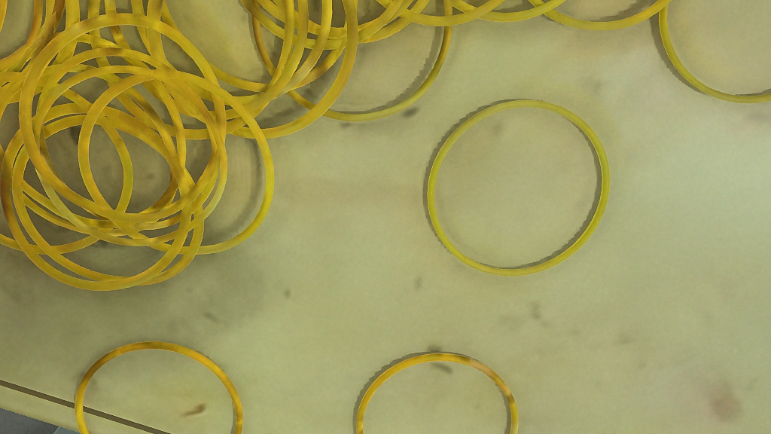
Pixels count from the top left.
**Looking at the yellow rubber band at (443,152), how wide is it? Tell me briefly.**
About 4.7 centimeters across.

